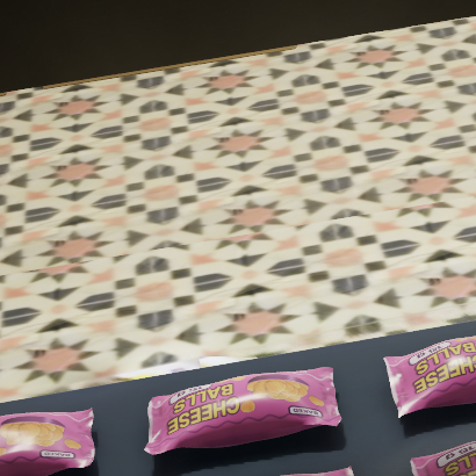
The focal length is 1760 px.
What would a ruler say the pink packet at (281,405) is, lengthwise? Give it in centimetres. Return JSON. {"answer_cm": 13.0}
